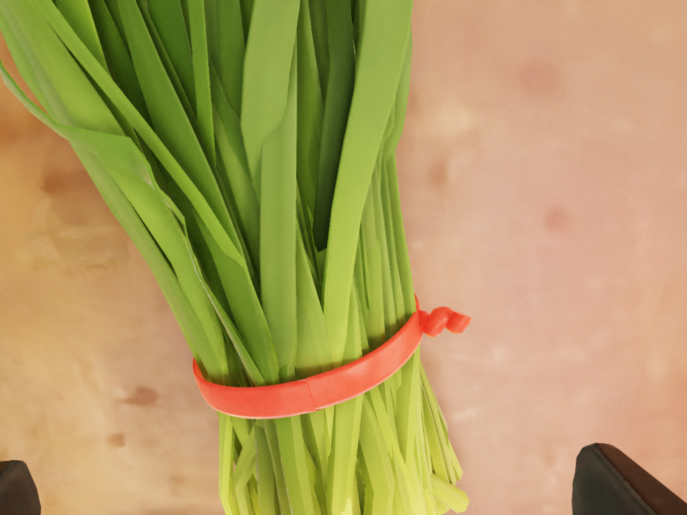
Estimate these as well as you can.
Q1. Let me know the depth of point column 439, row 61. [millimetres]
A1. ~194 millimetres

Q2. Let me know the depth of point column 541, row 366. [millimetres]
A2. ~235 millimetres

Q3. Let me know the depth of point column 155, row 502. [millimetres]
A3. ~248 millimetres

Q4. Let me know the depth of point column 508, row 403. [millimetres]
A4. ~240 millimetres

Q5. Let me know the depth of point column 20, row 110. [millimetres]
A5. ~192 millimetres

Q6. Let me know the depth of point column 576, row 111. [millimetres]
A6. ~201 millimetres

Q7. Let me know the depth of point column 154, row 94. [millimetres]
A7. ~136 millimetres

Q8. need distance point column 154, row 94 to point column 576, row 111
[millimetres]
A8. ~143 millimetres

